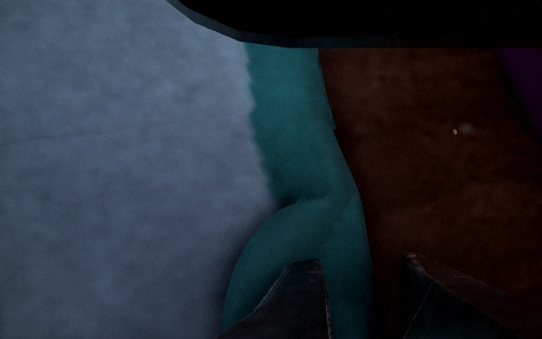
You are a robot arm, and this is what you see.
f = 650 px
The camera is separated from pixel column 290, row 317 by 6.1 cm.
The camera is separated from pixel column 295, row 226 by 9.3 cm.
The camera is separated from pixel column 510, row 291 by 12.2 cm.
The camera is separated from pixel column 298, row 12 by 2.0 cm.
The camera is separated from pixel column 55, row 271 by 9.6 cm.
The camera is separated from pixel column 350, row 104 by 12.7 cm.
